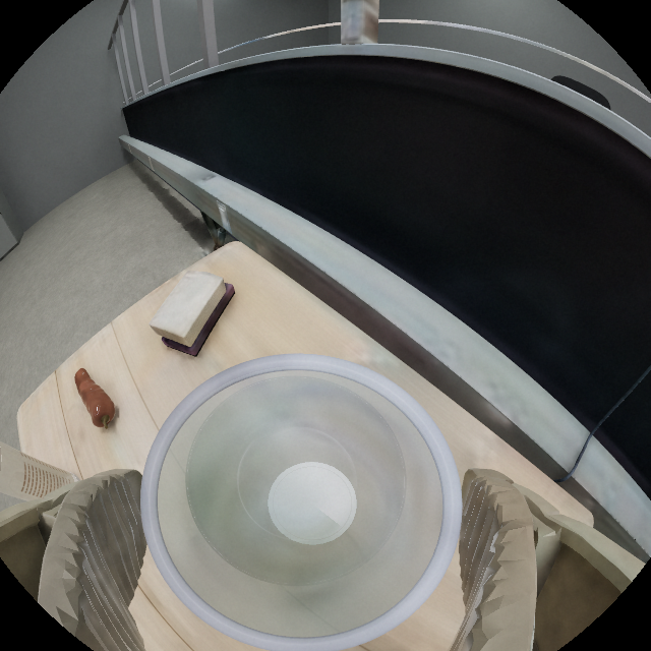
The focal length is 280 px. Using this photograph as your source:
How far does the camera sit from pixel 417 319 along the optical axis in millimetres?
424

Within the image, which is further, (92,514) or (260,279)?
(260,279)

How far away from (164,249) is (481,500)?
156.2 cm

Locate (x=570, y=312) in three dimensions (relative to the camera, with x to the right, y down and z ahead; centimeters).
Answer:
(37.6, -2.0, 30.6)

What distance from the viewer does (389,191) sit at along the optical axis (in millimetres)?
464

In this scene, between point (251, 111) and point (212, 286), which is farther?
point (251, 111)

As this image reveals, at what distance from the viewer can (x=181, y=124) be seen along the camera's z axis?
97.6 centimetres

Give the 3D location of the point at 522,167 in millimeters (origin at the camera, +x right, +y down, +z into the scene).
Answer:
(262, -210, 257)

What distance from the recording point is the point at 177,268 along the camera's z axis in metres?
1.154

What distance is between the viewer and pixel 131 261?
3.969 ft

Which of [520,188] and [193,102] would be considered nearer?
[520,188]

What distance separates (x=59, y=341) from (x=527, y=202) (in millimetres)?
1712

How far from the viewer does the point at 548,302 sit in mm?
332

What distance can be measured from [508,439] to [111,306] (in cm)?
148.3

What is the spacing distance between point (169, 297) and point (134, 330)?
0.338 ft

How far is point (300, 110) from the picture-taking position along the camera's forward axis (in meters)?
0.477

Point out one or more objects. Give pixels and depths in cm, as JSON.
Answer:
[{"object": "reddish-brown pepper", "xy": [106, 413], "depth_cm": 27.2}, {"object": "translucent plastic cup", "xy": [257, 528], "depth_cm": 12.8}, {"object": "dark purple rectangular block", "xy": [210, 322], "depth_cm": 37.1}, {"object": "off-white rectangular sponge", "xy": [196, 292], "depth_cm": 36.5}]

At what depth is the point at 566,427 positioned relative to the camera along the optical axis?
0.295 meters
